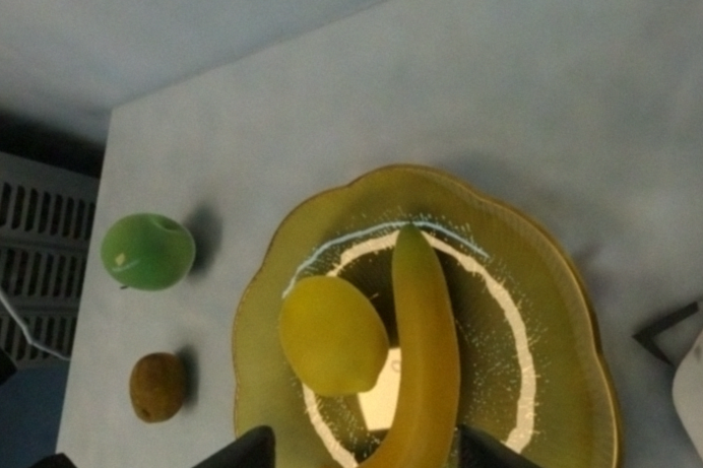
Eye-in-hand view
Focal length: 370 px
Vertically, in the tool's frame, how far is it from the tool tip's line to the green apple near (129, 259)? Reply in plain English.
=> 4.8 cm up relative to the gripper axis.
Please state the horizontal and vertical adjustment that aligns the gripper's axis with the yellow lemon. Reply in plain English.
=> Move 2.7 cm to the left and 0.5 cm up.
Left or right: which way must the jaws travel to line up with the green apple? Reply in plain English.
=> My answer: left.
Tell me how to nudge the arm so it's aiming right at the yellow banana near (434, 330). Reply in plain English.
=> Correction is 3.5 cm to the right and 1.3 cm up.
To center the gripper on the brown oval produce, go left or right? Reply in plain English.
=> The answer is left.
My fingers vs point (298, 4): how far apart, left to right? Reply in plain English.
=> 6.0 cm to the left, more or less.
Report point (298, 4)'s offset above or below the gripper's aim line in the gripper's frame. Reply in plain English.
=> 26.2 cm up in the wrist view.
